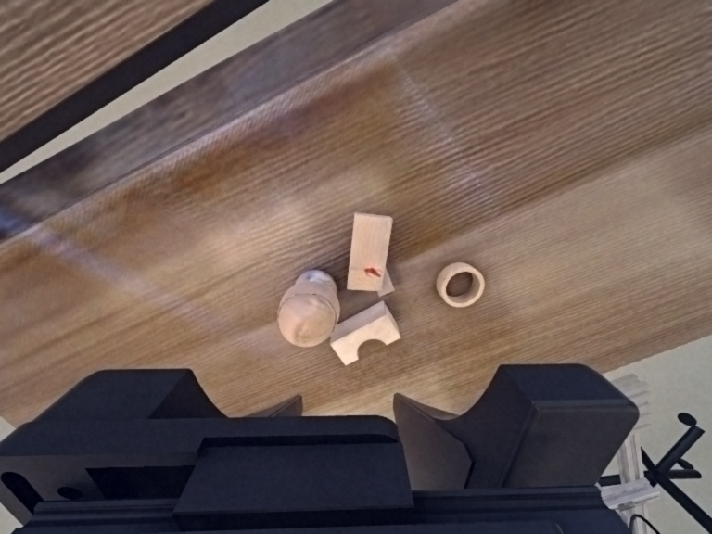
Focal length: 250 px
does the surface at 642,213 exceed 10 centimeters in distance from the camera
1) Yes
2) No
1) Yes
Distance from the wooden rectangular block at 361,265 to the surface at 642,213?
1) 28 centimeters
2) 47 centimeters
1) 28 centimeters
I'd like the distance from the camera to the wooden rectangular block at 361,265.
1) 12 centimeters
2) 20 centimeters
2) 20 centimeters
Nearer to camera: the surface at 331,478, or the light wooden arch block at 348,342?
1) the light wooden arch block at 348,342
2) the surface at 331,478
2) the surface at 331,478
